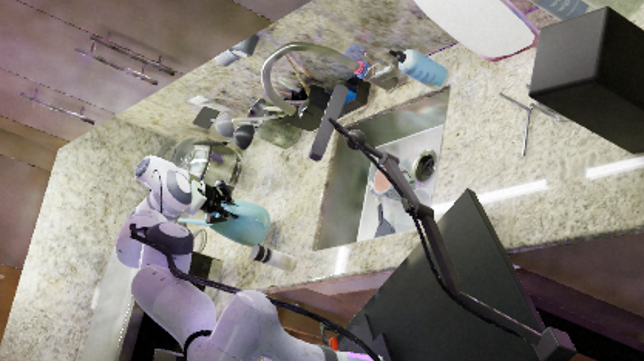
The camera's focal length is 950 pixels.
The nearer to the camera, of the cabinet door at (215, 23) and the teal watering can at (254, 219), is the cabinet door.
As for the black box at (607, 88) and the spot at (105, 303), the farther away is the spot at (105, 303).
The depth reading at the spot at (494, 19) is 2.16 m.
